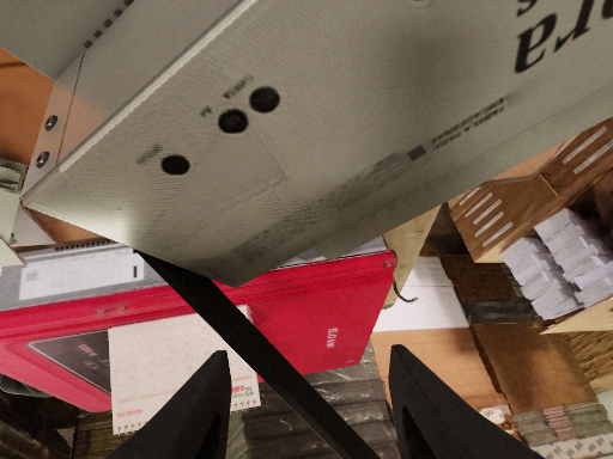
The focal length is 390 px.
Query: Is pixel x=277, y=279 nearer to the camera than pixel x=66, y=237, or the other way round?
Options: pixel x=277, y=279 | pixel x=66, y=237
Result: pixel x=66, y=237
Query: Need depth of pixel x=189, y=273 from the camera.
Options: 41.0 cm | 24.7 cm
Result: 24.7 cm
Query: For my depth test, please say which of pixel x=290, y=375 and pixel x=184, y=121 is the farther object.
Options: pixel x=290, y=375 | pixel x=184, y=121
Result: pixel x=290, y=375
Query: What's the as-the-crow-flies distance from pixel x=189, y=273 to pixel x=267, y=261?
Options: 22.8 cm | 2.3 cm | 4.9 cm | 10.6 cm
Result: 4.9 cm
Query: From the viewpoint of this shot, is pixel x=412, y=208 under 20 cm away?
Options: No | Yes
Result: No
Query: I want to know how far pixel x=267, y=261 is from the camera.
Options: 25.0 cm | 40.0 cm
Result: 25.0 cm
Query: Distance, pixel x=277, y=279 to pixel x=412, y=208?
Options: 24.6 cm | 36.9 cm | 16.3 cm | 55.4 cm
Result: 24.6 cm
